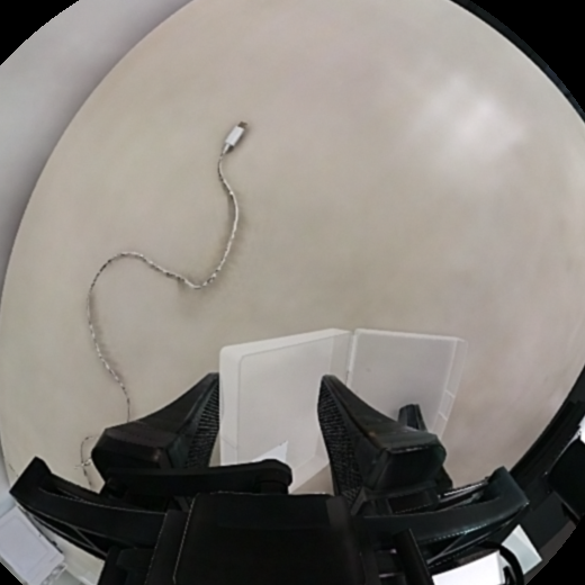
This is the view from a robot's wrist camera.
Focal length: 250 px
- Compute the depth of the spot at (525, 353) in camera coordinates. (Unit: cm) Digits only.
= 16.5
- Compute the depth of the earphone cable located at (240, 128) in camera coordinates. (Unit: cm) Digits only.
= 17.0
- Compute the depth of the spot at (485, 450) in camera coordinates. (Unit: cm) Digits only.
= 17.1
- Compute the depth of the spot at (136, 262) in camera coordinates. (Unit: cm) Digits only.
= 18.8
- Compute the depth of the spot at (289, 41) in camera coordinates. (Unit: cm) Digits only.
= 16.7
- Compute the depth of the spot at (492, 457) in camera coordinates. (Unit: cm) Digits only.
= 17.1
